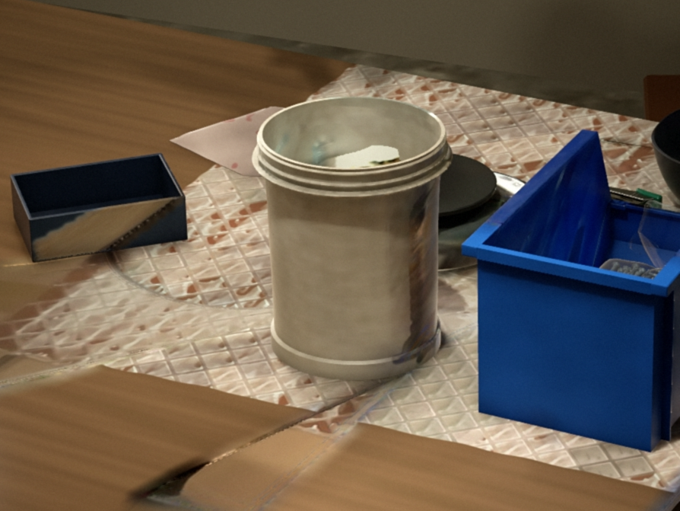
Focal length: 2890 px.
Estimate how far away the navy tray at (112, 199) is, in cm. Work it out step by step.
True size ≈ 14.5 cm
Edges: (15, 219), (184, 195)
Apparent size = √((184 - 15)² + (219 - 195)²) = 171 px
Depth = focal length × true size / apparent size = 2890 × 14.5 / 171 = 245.1 cm
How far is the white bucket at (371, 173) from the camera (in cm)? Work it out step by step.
True size ≈ 21.5 cm
Edges: (352, 96), (352, 379)
Apparent size = 379 - 96 = 283 px
Depth = focal length × true size / apparent size = 2890 × 21.5 / 283 = 219.6 cm
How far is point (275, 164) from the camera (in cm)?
210.5
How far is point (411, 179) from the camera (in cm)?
209.2
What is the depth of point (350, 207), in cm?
209.0
